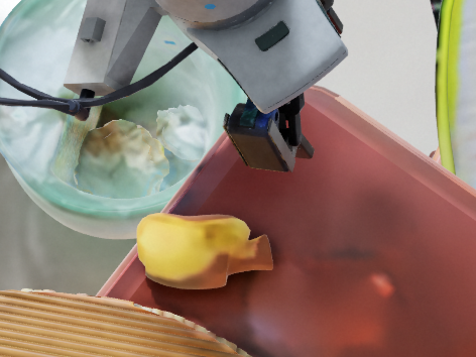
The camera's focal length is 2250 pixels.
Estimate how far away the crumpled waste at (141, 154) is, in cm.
231.8
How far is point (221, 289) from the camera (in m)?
1.599
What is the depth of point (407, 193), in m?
1.622
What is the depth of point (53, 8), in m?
2.181
